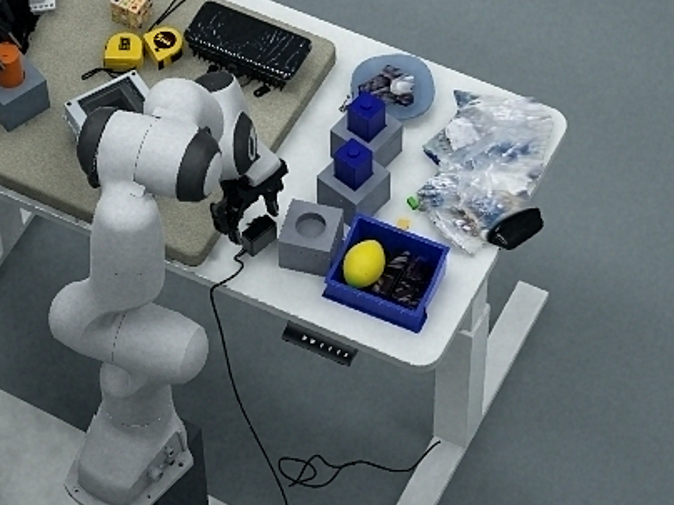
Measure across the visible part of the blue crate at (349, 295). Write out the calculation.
Real size ≈ 17.7 cm
Edges: (338, 254), (436, 291)
Size in pixels = √((436 − 338)² + (291 − 254)²) = 105 px
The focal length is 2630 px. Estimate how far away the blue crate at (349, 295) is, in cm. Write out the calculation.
Distance from the camera = focal length × real size ÷ size in pixels = 2630 × 17.7 ÷ 105 = 443.3 cm
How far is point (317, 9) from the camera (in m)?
5.773
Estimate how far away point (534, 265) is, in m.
5.370
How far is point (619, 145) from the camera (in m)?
5.539
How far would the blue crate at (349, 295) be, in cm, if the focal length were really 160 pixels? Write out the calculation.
Distance from the camera = focal length × real size ÷ size in pixels = 160 × 17.7 ÷ 105 = 27.0 cm
